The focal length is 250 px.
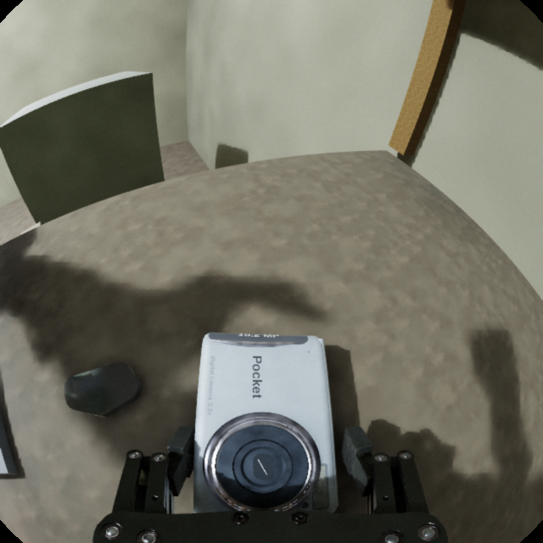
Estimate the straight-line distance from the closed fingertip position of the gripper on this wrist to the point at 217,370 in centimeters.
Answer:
4.5

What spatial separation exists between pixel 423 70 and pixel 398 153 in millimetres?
192

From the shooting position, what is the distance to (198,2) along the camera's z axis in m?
0.89

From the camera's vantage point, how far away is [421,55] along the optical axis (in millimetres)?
263

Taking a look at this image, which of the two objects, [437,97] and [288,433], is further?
[437,97]

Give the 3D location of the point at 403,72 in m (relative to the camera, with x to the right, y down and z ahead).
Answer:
(0.257, -0.388, 0.339)

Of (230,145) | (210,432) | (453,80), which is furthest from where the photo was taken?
(230,145)

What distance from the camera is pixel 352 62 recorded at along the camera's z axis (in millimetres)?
423

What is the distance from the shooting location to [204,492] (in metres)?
0.07

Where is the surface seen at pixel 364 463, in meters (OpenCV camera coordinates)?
(0.036, 0.074, 0.073)

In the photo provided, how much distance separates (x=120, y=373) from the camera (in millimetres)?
121

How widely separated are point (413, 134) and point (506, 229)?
237mm

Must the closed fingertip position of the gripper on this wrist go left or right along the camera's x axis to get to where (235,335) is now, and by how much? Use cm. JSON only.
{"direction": "left", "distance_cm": 1.8}

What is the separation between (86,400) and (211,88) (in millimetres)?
1555

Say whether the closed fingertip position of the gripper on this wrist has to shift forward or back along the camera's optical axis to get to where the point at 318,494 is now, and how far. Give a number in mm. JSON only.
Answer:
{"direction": "back", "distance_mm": 18}

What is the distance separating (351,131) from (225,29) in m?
0.94

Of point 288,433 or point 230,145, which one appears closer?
point 288,433

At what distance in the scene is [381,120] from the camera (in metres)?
0.44

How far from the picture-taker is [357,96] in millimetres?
463

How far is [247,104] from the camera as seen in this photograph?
2.956 feet

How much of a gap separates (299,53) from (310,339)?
78.8 cm

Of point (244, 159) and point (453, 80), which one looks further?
point (244, 159)

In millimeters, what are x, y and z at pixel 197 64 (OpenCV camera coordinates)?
(-488, -1364, 1225)

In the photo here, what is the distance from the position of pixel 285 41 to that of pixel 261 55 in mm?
161

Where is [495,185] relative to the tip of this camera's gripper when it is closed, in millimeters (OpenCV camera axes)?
(372, -223, 190)

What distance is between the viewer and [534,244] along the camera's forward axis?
0.819 ft

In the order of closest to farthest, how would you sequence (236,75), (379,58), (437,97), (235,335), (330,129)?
(235,335) < (437,97) < (379,58) < (330,129) < (236,75)
